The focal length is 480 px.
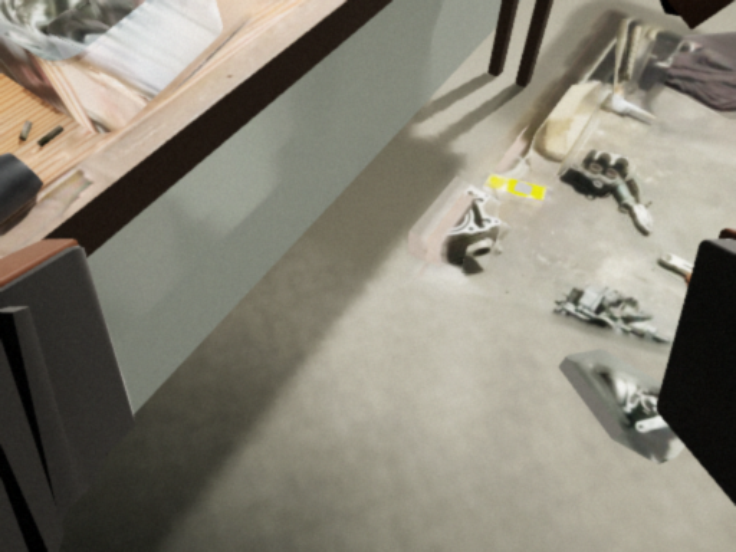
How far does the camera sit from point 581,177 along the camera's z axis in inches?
40.52

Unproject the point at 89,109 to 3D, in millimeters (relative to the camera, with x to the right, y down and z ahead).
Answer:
(-165, -98, 281)

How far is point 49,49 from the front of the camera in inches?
13.72

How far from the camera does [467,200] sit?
3.059 ft

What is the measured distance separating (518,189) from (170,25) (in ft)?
2.76

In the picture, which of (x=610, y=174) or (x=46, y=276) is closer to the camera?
(x=46, y=276)

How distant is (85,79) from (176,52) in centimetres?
7.1

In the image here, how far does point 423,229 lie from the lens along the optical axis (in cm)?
89.8

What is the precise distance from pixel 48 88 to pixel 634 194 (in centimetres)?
104.6

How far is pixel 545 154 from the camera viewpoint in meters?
1.03

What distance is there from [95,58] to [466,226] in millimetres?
718

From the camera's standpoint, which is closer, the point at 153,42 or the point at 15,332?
the point at 15,332

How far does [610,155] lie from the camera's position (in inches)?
40.77

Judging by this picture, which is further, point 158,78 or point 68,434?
point 158,78

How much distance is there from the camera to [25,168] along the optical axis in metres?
0.25

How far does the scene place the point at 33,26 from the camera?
0.34 metres

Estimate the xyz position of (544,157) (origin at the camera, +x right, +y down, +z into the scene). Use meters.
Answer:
(0.382, -0.257, 1.031)
